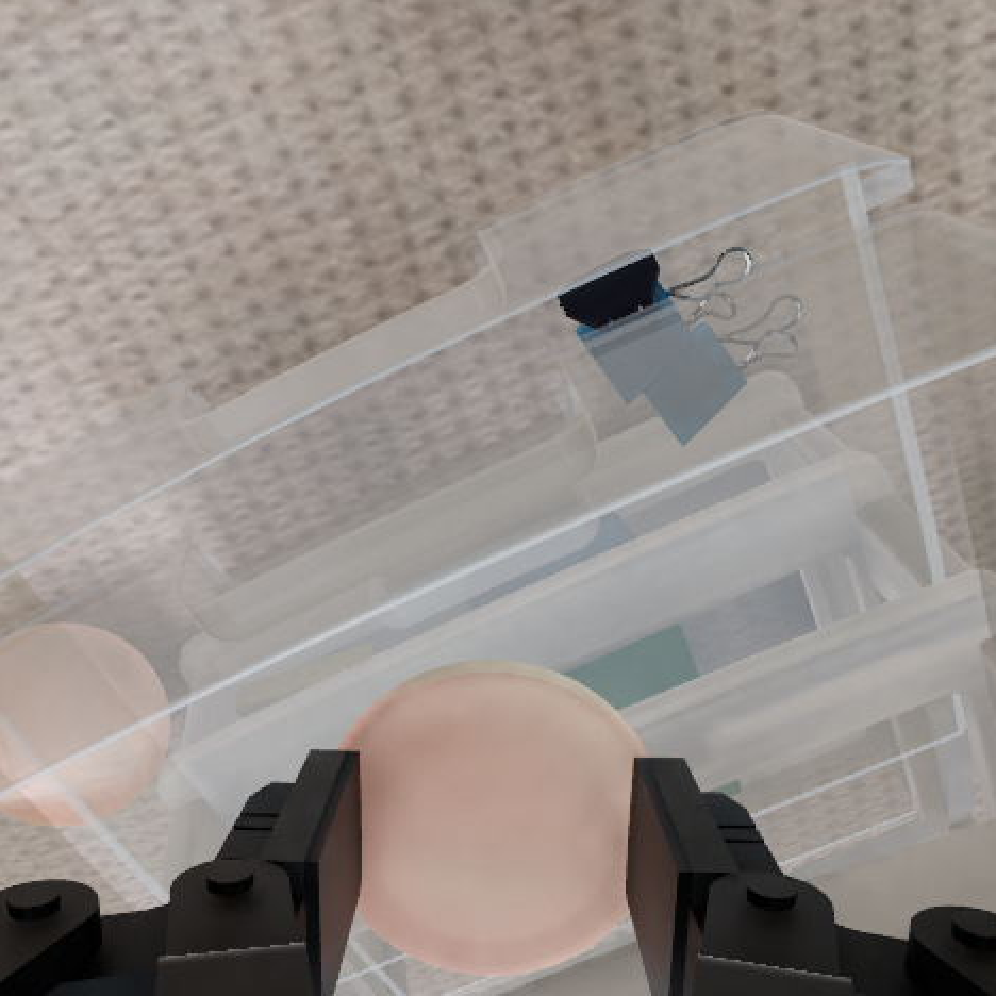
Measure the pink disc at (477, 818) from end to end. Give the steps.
Physical size ≈ 3.8 cm
Opposite edges: (362, 831), (629, 803)
Apparent size = √((629 - 362)² + (831 - 803)²) = 268 px
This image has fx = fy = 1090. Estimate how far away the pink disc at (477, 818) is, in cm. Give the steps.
Depth = focal length × physical size / apparent size = 1090 × 3.8 / 268 = 15.5 cm
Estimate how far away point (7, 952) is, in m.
0.099
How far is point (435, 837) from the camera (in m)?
0.157
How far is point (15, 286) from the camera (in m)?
0.290
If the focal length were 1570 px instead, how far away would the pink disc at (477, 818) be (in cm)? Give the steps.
Depth = focal length × physical size / apparent size = 1570 × 3.8 / 268 = 22.3 cm
